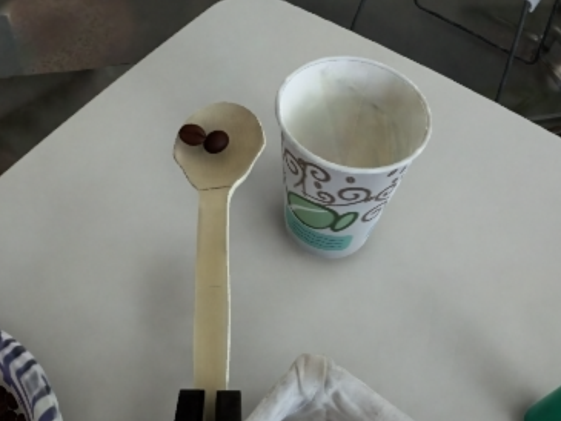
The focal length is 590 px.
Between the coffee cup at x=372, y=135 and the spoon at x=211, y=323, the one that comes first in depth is the spoon.
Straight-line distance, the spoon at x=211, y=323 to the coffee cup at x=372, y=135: 239mm.
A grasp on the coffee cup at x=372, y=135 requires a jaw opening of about 81mm.
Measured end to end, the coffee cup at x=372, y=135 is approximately 120mm.
